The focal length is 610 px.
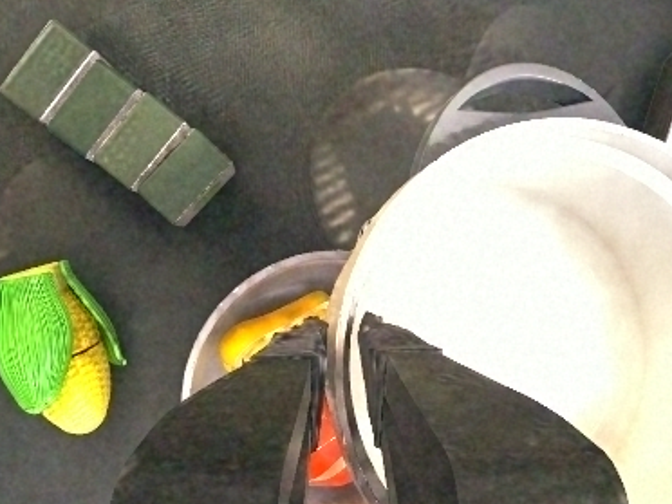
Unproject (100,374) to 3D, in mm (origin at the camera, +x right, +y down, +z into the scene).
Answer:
(-104, 54, 262)

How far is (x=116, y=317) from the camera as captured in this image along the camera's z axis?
28.8 cm

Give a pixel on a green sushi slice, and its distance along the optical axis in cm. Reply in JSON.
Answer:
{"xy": [82, 120], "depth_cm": 24.9}

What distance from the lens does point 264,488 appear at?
69 mm

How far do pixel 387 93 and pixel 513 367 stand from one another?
158mm

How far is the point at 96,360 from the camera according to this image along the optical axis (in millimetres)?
260

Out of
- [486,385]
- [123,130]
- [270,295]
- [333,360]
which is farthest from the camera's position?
[270,295]

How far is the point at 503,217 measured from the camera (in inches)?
7.92

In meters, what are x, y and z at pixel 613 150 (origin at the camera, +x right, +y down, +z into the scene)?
(0.071, -0.026, 0.158)

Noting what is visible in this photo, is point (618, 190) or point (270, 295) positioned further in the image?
point (270, 295)

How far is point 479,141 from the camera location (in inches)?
5.57

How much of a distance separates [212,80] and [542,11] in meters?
0.167

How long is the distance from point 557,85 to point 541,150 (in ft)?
0.059

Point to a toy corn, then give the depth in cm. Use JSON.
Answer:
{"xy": [35, 302], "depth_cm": 24.4}

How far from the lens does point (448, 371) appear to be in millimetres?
104

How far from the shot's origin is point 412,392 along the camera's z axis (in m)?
0.093

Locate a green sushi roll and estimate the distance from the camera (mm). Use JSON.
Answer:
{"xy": [38, 80], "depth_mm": 247}

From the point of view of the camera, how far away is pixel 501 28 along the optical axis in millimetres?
307

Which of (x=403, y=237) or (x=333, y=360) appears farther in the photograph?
(x=403, y=237)

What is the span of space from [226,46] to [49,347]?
0.160 meters
